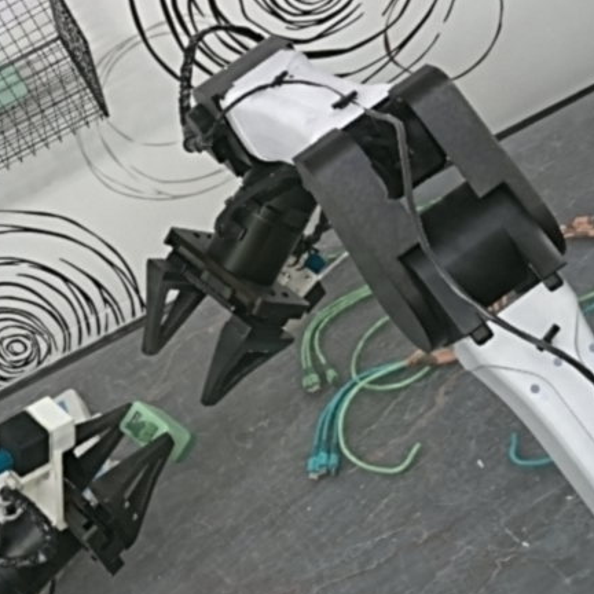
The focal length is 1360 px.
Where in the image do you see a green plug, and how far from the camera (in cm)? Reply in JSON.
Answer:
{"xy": [153, 421], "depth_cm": 102.3}

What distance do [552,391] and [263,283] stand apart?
318 mm

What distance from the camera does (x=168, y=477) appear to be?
122.2 cm

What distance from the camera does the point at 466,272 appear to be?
0.712 metres

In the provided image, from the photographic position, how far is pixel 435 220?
722 millimetres

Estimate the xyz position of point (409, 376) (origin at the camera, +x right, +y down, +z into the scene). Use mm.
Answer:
(95, 67, 1189)

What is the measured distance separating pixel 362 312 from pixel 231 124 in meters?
0.417

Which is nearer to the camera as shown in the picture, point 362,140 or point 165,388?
point 362,140

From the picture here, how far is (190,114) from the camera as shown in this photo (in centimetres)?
91.8

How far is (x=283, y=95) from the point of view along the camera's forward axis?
2.687 feet

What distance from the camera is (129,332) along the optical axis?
56.89 inches

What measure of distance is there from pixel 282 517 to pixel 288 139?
416mm

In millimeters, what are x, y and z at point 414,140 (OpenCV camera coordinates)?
(64, -85, 743)

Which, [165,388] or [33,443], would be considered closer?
[33,443]

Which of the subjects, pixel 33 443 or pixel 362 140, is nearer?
pixel 362 140

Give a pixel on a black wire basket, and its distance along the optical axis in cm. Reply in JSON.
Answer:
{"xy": [73, 57], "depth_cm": 107.9}

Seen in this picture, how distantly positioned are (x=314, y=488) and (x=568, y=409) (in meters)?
0.456

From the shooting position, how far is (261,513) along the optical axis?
1.142 m

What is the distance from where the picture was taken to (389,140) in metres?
0.713
